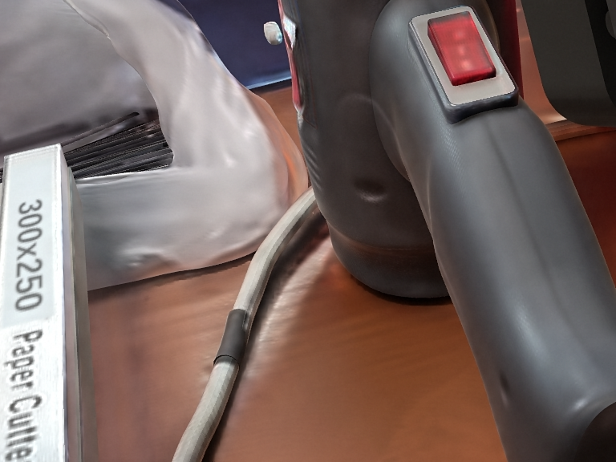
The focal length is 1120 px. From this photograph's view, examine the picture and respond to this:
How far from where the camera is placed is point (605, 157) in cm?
41.0

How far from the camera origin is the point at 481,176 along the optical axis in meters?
0.254

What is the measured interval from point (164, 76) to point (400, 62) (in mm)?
141

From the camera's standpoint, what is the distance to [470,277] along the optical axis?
25.2cm

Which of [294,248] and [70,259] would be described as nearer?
[70,259]

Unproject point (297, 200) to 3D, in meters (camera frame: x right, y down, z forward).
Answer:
(-0.004, -0.011, 0.395)

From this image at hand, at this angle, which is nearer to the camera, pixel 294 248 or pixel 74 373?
pixel 74 373

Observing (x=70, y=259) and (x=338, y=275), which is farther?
(x=338, y=275)

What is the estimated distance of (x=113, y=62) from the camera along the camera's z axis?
0.469 meters

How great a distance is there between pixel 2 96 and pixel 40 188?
146mm

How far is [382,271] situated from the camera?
0.350 m

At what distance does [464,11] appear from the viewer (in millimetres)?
277

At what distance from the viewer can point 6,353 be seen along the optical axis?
267 millimetres

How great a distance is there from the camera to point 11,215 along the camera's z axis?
330 mm

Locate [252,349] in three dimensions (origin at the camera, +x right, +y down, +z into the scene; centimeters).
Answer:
(-1.7, 3.6, 34.3)

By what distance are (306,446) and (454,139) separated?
3.73 inches

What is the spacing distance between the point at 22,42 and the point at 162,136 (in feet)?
0.226
